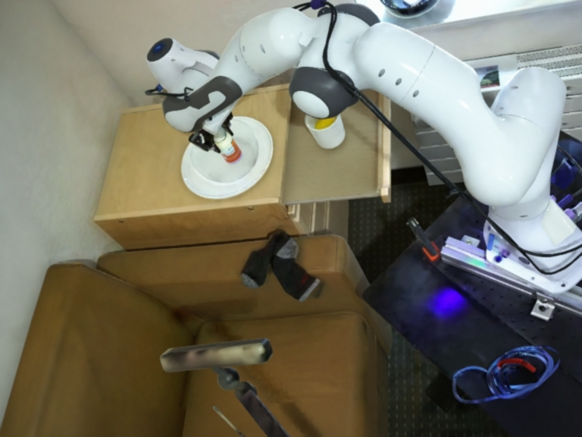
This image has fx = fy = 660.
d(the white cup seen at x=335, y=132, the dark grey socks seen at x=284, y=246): 0.3 metres
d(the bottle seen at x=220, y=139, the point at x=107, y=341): 0.6 metres
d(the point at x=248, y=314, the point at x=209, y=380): 0.2 metres
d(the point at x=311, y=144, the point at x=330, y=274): 0.4 metres
